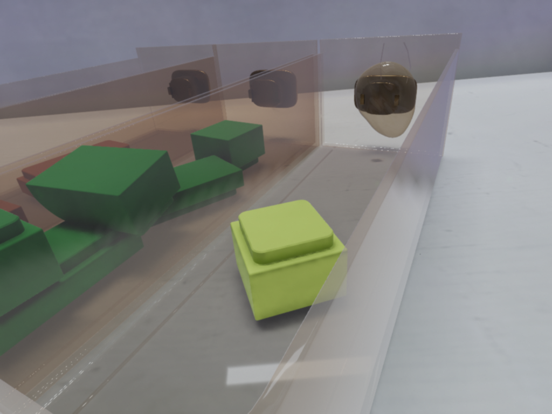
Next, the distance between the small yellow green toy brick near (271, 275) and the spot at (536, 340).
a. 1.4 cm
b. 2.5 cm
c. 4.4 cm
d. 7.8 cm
d. 7.8 cm

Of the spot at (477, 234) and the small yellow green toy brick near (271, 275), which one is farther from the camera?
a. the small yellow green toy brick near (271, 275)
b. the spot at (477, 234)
b. the spot at (477, 234)

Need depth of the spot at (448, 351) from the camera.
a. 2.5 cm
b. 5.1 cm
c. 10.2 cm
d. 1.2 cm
c. 10.2 cm

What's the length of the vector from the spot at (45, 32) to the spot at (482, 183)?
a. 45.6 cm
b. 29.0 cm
a. 45.6 cm

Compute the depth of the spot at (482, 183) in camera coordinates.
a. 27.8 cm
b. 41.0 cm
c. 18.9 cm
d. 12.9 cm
c. 18.9 cm

